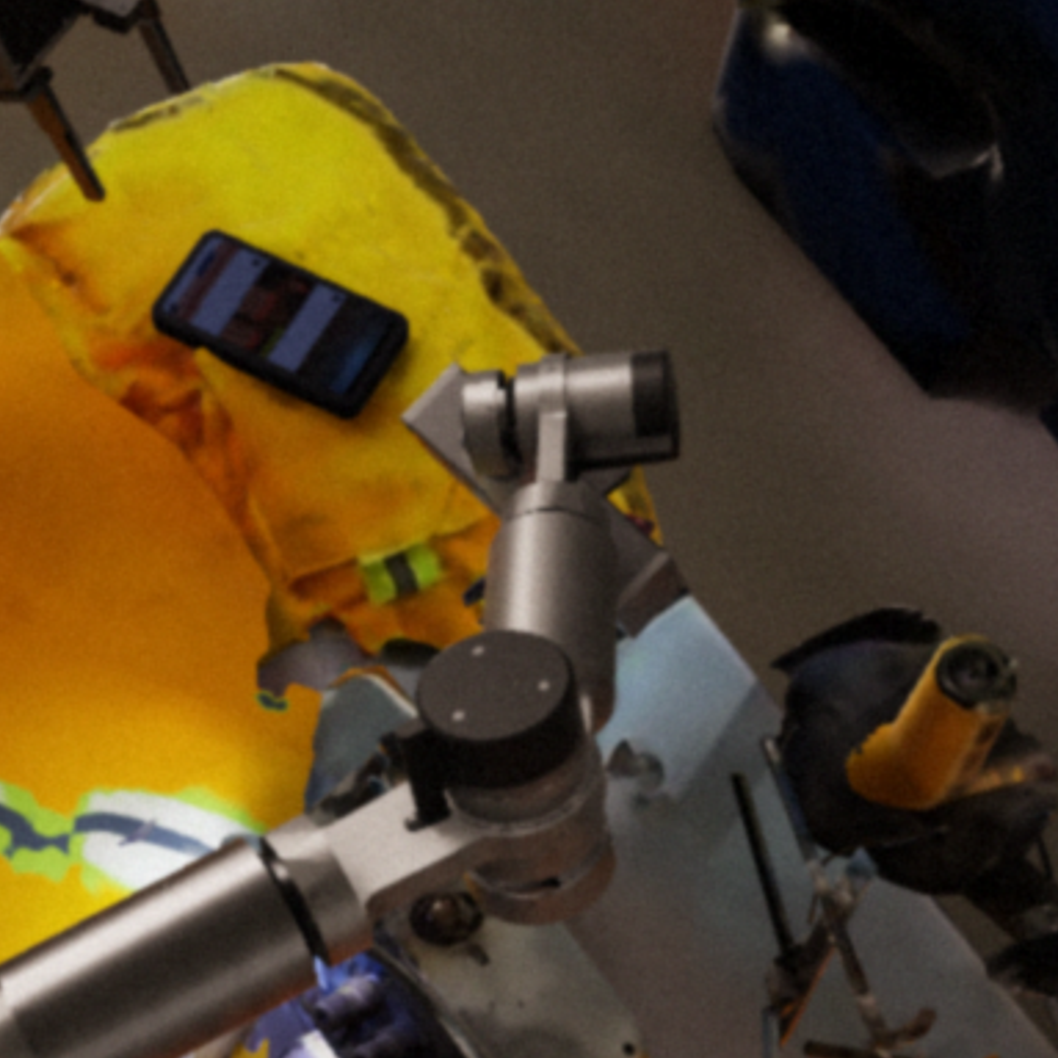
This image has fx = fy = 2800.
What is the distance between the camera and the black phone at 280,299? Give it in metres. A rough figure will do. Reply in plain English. Looks like 1.8 m.
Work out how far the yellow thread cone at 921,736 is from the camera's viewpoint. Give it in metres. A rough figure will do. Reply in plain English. I'd say 1.4 m.
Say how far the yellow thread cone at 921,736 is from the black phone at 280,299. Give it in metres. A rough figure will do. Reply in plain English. approx 0.6 m
